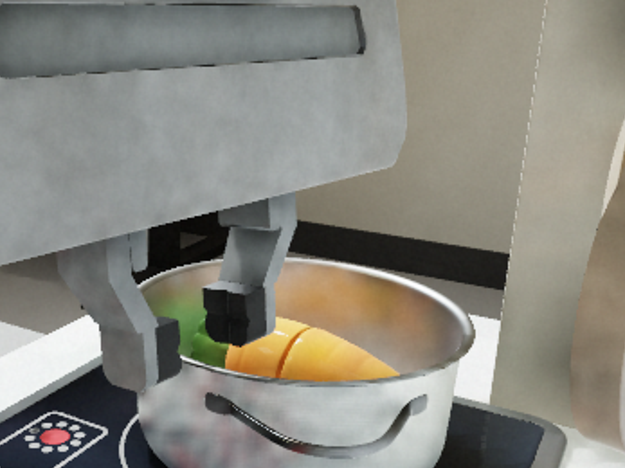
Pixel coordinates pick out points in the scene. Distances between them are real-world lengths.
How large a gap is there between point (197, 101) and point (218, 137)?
0.01 meters

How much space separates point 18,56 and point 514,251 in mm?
225

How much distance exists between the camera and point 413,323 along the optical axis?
32.6cm

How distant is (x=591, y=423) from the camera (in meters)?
0.14

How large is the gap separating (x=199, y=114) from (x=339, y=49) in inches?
2.84

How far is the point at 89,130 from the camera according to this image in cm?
17.9

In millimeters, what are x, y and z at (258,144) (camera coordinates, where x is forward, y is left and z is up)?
(229, 16, 25)

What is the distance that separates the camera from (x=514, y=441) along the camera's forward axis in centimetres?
32.0

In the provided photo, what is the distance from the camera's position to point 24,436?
0.939 feet

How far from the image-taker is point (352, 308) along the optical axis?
0.34 m

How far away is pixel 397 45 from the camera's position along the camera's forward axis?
28.8 cm

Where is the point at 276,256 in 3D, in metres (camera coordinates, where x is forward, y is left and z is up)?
(0.255, 0.012, -0.007)

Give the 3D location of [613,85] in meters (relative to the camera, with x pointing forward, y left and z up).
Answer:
(0.310, -0.104, 0.052)

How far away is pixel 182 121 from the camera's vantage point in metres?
0.20

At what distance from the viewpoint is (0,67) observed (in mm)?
161

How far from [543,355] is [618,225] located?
22.0cm
